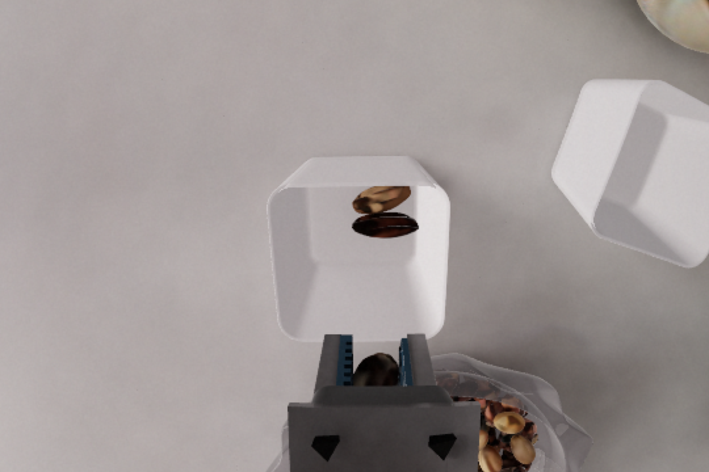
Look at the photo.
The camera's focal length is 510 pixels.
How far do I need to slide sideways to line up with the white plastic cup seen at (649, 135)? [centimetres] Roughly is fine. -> It comes to 14cm right.
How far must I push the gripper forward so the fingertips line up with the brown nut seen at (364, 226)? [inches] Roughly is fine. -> Approx. 3in.
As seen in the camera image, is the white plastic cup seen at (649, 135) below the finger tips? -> No.
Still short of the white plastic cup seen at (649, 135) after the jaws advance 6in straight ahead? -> No.
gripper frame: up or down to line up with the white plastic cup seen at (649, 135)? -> It's up.
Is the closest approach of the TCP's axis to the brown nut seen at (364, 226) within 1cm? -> No.
